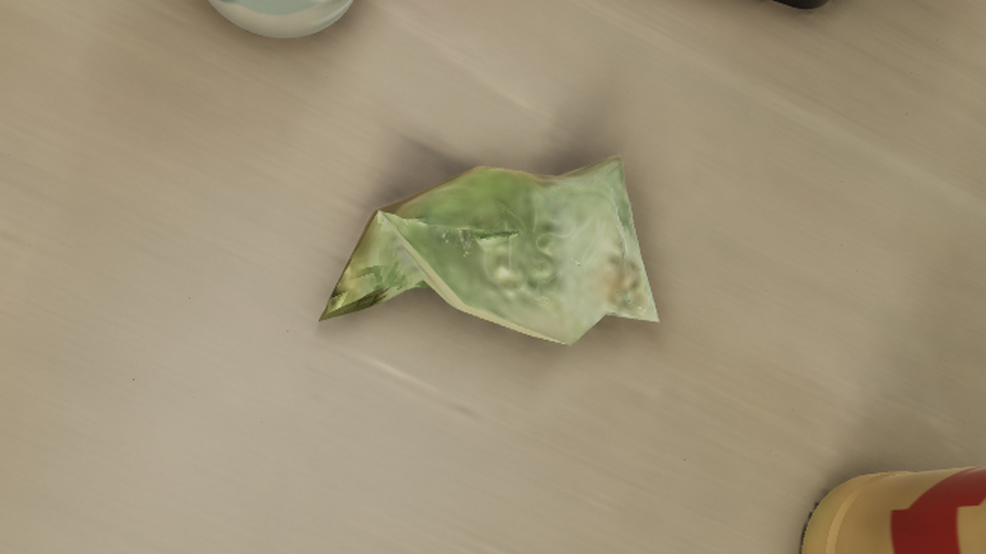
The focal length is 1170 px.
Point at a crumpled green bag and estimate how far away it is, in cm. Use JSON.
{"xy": [576, 222], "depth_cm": 35.3}
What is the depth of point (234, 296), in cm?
35.9
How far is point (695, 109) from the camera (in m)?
0.422
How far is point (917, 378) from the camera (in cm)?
42.8
